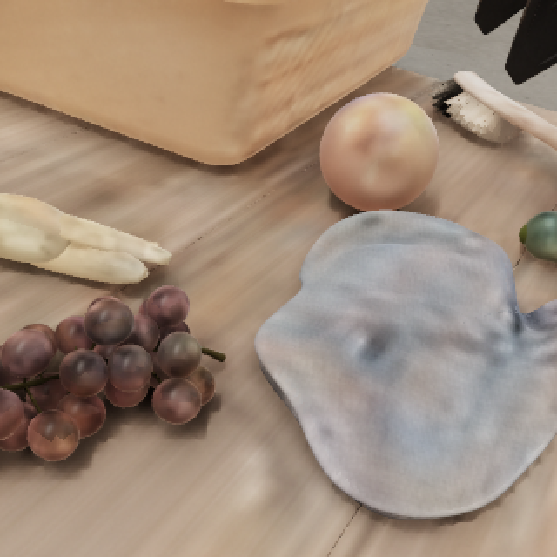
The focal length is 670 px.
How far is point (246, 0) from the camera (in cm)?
34.7
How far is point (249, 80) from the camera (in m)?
0.397
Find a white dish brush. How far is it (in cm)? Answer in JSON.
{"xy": [467, 89], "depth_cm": 53.8}
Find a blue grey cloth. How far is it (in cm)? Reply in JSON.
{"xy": [397, 402], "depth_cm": 27.2}
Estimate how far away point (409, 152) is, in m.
0.376
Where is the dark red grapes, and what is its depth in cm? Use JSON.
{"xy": [115, 357], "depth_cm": 25.0}
